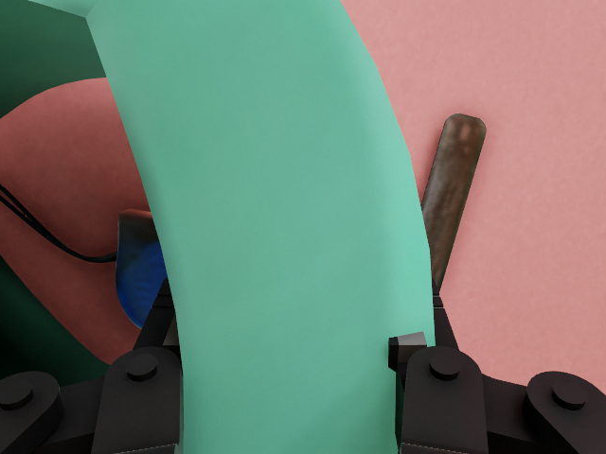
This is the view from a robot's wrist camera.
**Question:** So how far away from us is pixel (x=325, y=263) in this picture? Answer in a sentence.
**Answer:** Pixel (x=325, y=263) sits 9.3 centimeters from the camera.

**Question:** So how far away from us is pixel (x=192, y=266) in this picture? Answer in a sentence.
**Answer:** Pixel (x=192, y=266) sits 8.9 centimeters from the camera.

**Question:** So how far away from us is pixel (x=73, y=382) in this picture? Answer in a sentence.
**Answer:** Pixel (x=73, y=382) sits 24.9 centimeters from the camera.

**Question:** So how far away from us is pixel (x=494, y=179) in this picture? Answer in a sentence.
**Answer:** Pixel (x=494, y=179) sits 27.8 centimeters from the camera.

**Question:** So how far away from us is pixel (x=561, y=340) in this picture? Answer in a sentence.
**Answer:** Pixel (x=561, y=340) sits 28.8 centimeters from the camera.

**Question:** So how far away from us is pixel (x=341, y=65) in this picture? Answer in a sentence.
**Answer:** Pixel (x=341, y=65) sits 9.0 centimeters from the camera.

